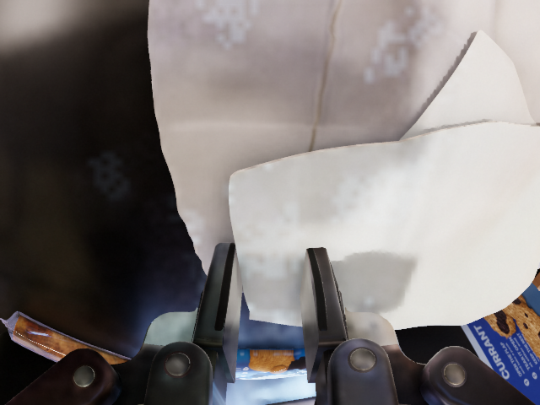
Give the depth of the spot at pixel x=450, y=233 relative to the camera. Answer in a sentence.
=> The range from the camera to the spot at pixel x=450, y=233 is 0.087 meters.
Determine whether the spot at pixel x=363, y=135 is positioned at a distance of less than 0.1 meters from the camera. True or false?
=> True
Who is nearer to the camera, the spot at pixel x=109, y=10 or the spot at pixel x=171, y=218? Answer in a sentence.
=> Between the spot at pixel x=109, y=10 and the spot at pixel x=171, y=218, the one that comes first in depth is the spot at pixel x=109, y=10.
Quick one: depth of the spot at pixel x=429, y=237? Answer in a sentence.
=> Measured from the camera, the spot at pixel x=429, y=237 is 0.085 meters away.
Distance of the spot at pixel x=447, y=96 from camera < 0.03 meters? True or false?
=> False
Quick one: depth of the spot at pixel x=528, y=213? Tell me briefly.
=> The depth of the spot at pixel x=528, y=213 is 0.091 meters.
